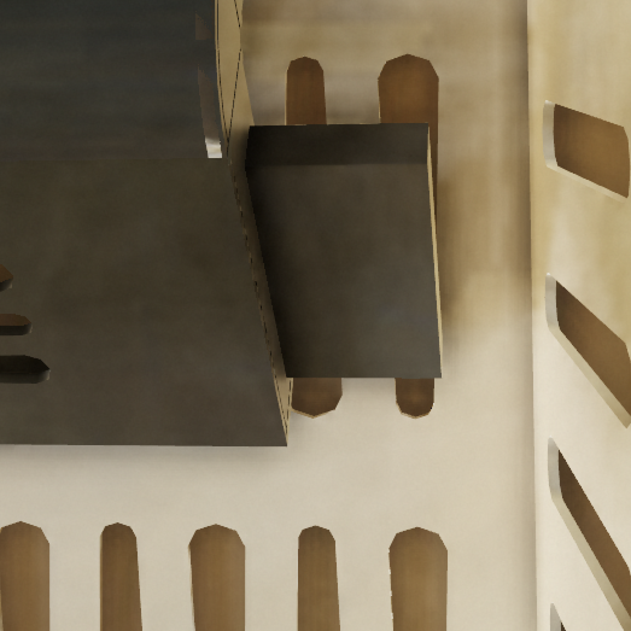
**Camera distance of point x=15, y=38 (centimetres)? Round it. Say it as you would aloud.**
fourteen centimetres

**Depth of point x=523, y=305 from the viewer (centimetres)? Round it. Say it as you would aloud.**
nineteen centimetres

**Quick one: depth of point x=167, y=45 (centimetres)? Round it. Say it as you would aloud.**
fourteen centimetres

**depth of point x=31, y=249
(in centimetres) Round it. Say it as you would aloud.**
sixteen centimetres

**Point x=173, y=414 is how far from the camera (centimetres)? Round it. Say it as you would aloud.**
eighteen centimetres

**If you measured straight from point x=173, y=414 to point x=183, y=244 with a ruler, what would you get (centimetres)? Round it. Say it as you would aloud.**
three centimetres

**More than 7 centimetres between the camera and point x=183, y=244?**
yes

**How much distance separates the camera from point x=466, y=249 (centimetres)? Round it. Say it as you would aloud.**
nineteen centimetres

